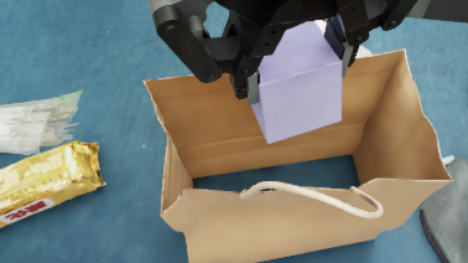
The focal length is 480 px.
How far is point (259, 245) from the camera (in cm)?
43.4
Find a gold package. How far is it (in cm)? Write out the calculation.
Pixel: (16, 190)
Opposite edges: (4, 167), (23, 218)
Apparent span = √((23 - 4)² + (218 - 167)²) = 54 px
True span ≈ 6.2 cm
Distance = focal length × true span / apparent span = 480 × 6.2 / 54 = 55.1 cm
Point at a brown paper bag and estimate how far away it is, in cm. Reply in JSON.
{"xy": [406, 160], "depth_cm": 42.1}
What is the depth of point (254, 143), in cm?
53.4
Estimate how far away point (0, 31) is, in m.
0.69
